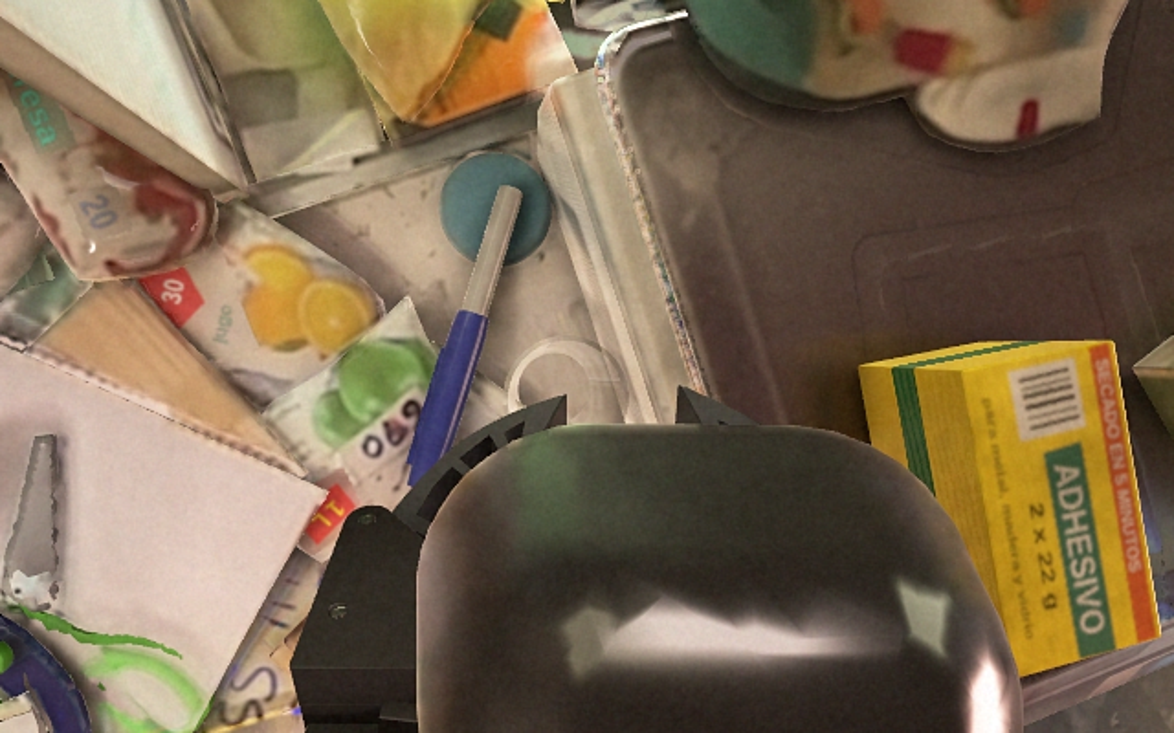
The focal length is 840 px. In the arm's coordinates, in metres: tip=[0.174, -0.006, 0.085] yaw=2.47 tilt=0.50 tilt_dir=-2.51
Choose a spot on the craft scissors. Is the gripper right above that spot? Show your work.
Craft scissors: at (39, 552)
Going straight down, the gripper lands at: (547, 370)
Error right in the picture: about -0.194 m
Error up in the picture: about -0.066 m
Picture right, in the arm's axes = (cos(yaw), sin(yaw)) = (cos(2.47), sin(2.47)) = (-0.783, 0.622)
Picture up, in the arm's axes = (-sin(yaw), cos(yaw)) = (-0.622, -0.783)
Move = error right * picture right + error up * picture up = -0.194 * (-0.783, 0.622) + (-0.066) * (-0.622, -0.783) = (0.193, -0.069) m
Goal = tip + move = (0.174, -0.006) + (0.193, -0.069) = (0.367, -0.075) m
Distance to move = sqrt(0.193^2 + (-0.069)^2) = 0.205 m
Lined up (within 0.02 m)? 0.205 >= 0.02, so no
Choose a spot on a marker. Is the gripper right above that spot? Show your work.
Marker: at (501, 226)
Going straight down, the gripper lands at: (547, 370)
Error right in the picture: about -0.020 m
Error up in the picture: about 0.059 m
Picture right, in the arm's axes = (cos(yaw), sin(yaw)) = (cos(2.47), sin(2.47)) = (-0.783, 0.622)
Picture up, in the arm's axes = (-sin(yaw), cos(yaw)) = (-0.622, -0.783)
Move = error right * picture right + error up * picture up = -0.020 * (-0.783, 0.622) + 0.059 * (-0.622, -0.783) = (-0.021, -0.059) m
Goal = tip + move = (0.174, -0.006) + (-0.021, -0.059) = (0.153, -0.065) m
Distance to move = sqrt((-0.021)^2 + (-0.059)^2) = 0.063 m
Lined up (within 0.02 m)? 0.063 >= 0.02, so no
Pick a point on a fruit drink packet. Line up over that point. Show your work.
Fruit drink packet: at (261, 283)
Going straight down, the gripper lands at: (547, 370)
Error right in the picture: about -0.111 m
Error up in the picture: about 0.035 m
Picture right, in the arm's axes = (cos(yaw), sin(yaw)) = (cos(2.47), sin(2.47)) = (-0.783, 0.622)
Picture up, in the arm's axes = (-sin(yaw), cos(yaw)) = (-0.622, -0.783)
Move = error right * picture right + error up * picture up = -0.111 * (-0.783, 0.622) + 0.035 * (-0.622, -0.783) = (0.065, -0.096) m
Goal = tip + move = (0.174, -0.006) + (0.065, -0.096) = (0.239, -0.102) m
Distance to move = sqrt(0.065^2 + (-0.096)^2) = 0.116 m
Lined up to begin with (within 0.02 m)? 0.116 >= 0.02, so no
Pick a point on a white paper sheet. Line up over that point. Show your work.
White paper sheet: at (184, 583)
Going straight down, the gripper lands at: (547, 370)
Error right in the picture: about -0.143 m
Error up in the picture: about -0.080 m
Picture right, in the arm's axes = (cos(yaw), sin(yaw)) = (cos(2.47), sin(2.47)) = (-0.783, 0.622)
Picture up, in the arm's axes = (-sin(yaw), cos(yaw)) = (-0.622, -0.783)
Move = error right * picture right + error up * picture up = -0.143 * (-0.783, 0.622) + (-0.080) * (-0.622, -0.783) = (0.162, -0.026) m
Goal = tip + move = (0.174, -0.006) + (0.162, -0.026) = (0.336, -0.032) m
Distance to move = sqrt(0.162^2 + (-0.026)^2) = 0.164 m
Lined up to begin with (within 0.02 m)? 0.164 >= 0.02, so no
